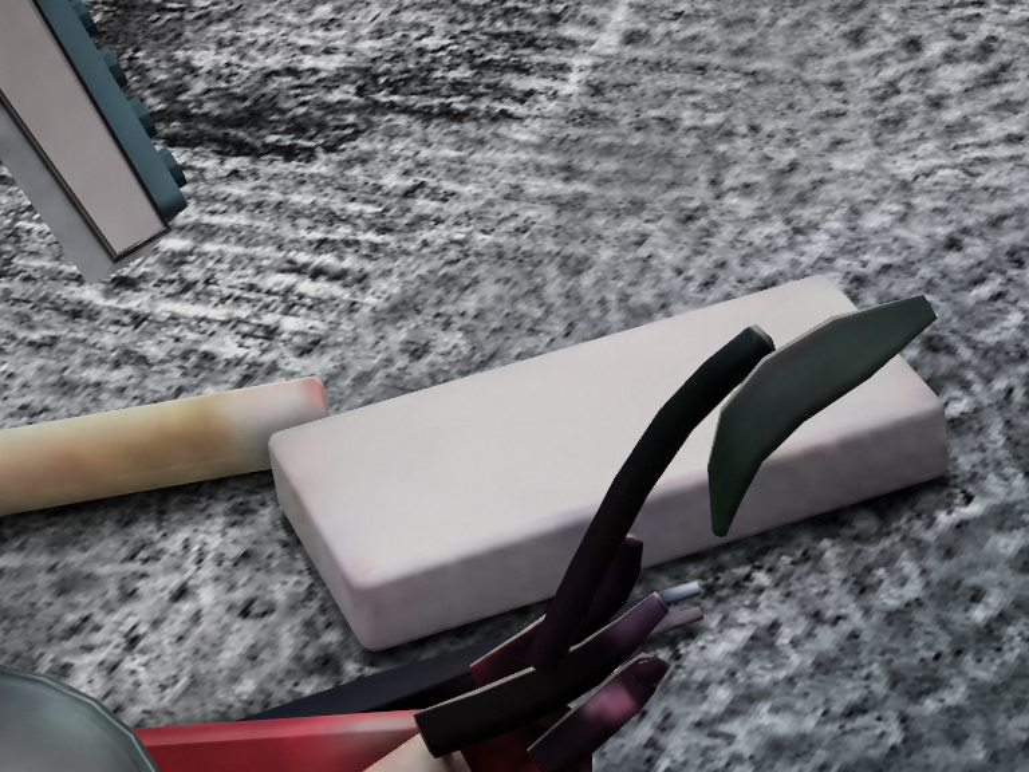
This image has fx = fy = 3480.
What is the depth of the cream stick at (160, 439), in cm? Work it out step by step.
Real span ~ 1.3 cm
Endpoints: (154, 403), (168, 486)
Span in the image = sqrt((168 - 154)**2 + (486 - 403)**2) = 84 px
Distance from the camera = focal length * real span / span in the image = 3480 * 1.3 / 84 = 53.9 cm
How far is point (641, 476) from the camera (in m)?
0.37
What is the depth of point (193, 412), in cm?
52.5
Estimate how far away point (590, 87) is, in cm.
62.7
